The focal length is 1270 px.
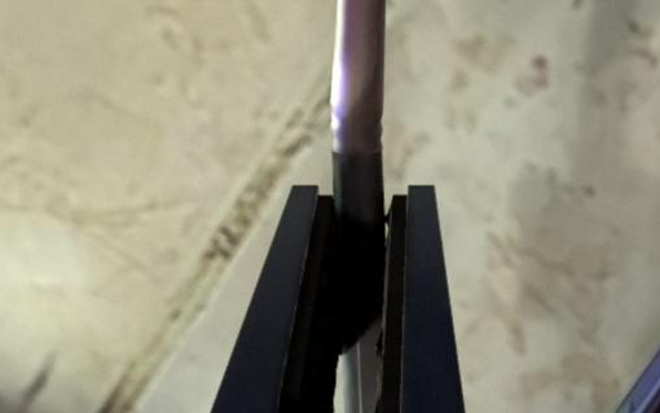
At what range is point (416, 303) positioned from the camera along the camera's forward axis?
0.142 metres

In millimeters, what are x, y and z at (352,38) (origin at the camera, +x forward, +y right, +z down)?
(158, 3, -21)

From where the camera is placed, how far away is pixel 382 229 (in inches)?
6.72

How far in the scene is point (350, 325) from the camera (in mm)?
178

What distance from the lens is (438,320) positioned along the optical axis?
139 millimetres

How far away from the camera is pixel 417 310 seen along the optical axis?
0.463 feet

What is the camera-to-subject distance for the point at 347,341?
179 mm

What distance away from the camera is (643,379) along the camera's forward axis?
223 millimetres

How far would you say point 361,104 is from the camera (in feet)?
0.528

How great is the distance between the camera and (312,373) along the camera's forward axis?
0.138 metres
